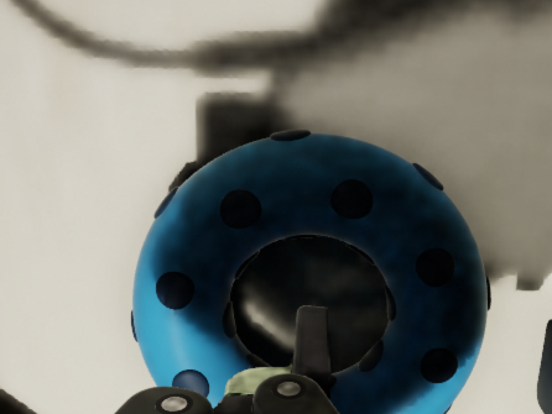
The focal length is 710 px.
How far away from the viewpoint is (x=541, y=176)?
0.195 meters

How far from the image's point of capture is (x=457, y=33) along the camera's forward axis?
7.39 inches

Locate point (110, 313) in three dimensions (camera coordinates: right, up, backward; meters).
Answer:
(-0.049, -0.032, -0.213)

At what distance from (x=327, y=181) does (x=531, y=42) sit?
68 mm

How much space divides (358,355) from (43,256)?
98mm

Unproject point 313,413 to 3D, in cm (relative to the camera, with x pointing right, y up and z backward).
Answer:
(0.6, -3.3, -10.9)

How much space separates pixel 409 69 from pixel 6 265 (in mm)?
128

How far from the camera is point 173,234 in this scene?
17.8 cm

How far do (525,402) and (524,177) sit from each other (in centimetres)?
7.2

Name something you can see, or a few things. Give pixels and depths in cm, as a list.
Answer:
- blue ring toy (256, 202): 17.2 cm

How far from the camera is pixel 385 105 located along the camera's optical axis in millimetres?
193

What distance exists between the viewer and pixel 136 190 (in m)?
0.203

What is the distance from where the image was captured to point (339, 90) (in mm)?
193

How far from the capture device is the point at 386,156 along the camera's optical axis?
0.177 metres

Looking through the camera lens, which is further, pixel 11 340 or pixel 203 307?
pixel 11 340

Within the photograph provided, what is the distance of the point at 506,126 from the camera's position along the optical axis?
19.3 centimetres
